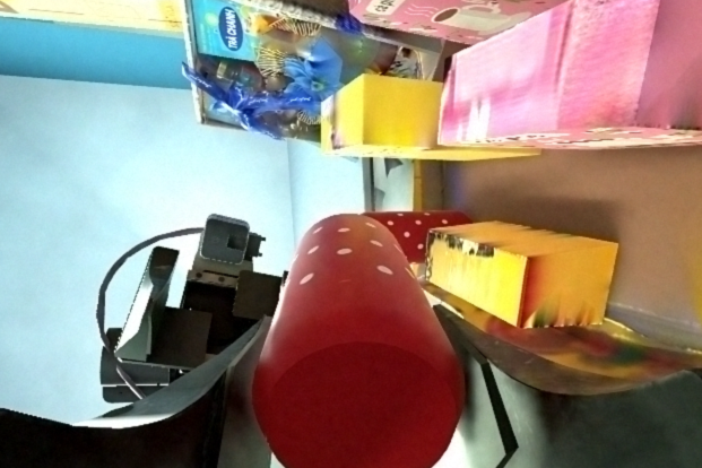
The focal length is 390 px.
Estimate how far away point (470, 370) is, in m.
0.10
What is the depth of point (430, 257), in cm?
36.7
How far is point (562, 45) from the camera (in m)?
0.14
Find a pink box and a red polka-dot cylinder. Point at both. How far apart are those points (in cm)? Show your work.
Pink box: pixel (674, 40), depth ≈ 13.4 cm
Red polka-dot cylinder: pixel (370, 377), depth ≈ 9.2 cm
Difference in the image plane ≈ 15.1 cm
Depth difference = 13.4 - 9.2 = 4.2 cm
Distance = √(difference in the image plane² + depth difference²) = √(15.1² + 4.2²) = 15.7 cm
